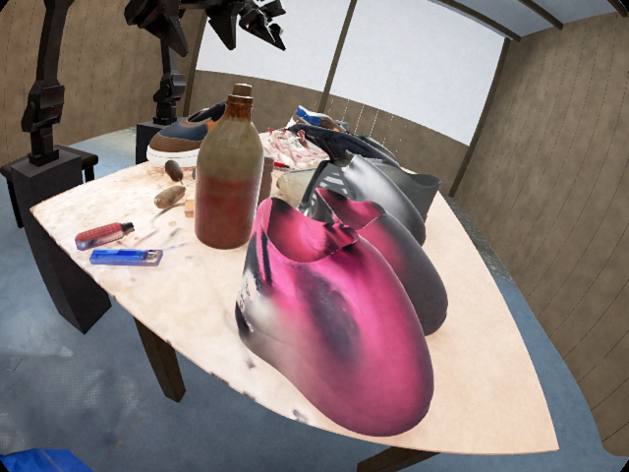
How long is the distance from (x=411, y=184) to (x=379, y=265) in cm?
32.7

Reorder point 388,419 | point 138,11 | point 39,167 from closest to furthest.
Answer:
point 388,419 < point 138,11 < point 39,167

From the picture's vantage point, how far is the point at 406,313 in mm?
158

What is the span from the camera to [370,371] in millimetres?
138

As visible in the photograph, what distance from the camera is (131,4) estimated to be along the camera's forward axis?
163 mm

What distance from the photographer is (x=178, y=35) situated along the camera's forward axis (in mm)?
215

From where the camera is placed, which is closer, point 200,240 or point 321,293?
point 321,293

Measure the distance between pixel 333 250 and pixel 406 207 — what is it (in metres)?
0.20

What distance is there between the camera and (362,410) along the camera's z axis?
0.14m

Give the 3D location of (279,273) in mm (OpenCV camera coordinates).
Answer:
(-22, 24, 169)

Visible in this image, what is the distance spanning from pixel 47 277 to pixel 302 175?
703 mm

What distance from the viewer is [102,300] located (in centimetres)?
59.5

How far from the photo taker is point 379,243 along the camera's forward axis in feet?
0.75

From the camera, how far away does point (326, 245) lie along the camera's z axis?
22.6cm

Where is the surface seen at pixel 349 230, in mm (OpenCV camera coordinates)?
(26, -4, 201)

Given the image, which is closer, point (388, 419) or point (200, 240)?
point (388, 419)

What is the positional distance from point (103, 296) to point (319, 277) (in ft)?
2.56
